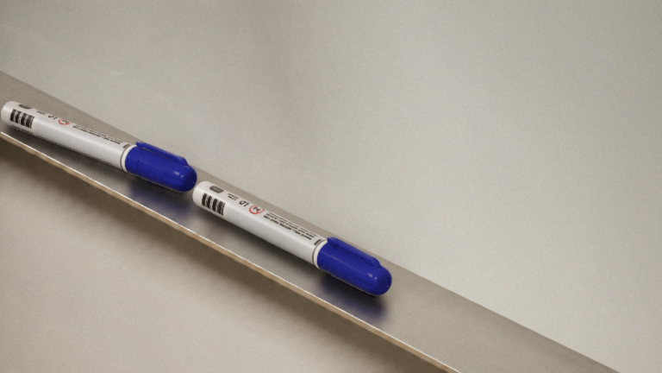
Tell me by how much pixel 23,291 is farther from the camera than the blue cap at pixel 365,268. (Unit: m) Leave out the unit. 0.34
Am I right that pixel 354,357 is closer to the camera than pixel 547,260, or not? No.
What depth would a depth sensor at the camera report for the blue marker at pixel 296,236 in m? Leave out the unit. 1.19
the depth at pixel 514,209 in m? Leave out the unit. 1.12
